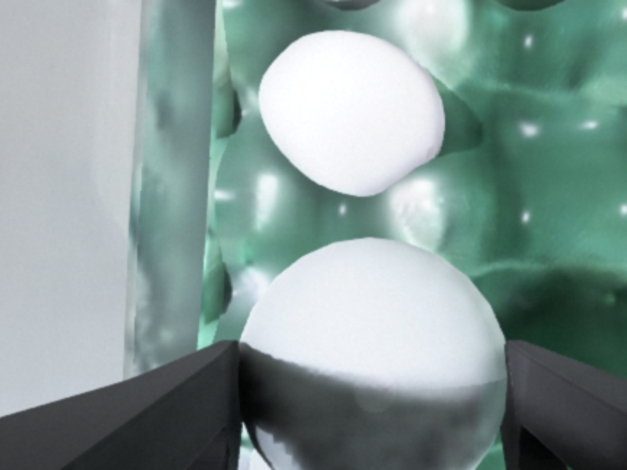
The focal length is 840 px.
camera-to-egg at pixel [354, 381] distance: 4.2 inches
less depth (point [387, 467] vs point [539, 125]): point [387, 467]
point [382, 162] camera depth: 8.3 inches
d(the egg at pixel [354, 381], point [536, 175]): 5.7 inches
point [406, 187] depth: 8.4 inches
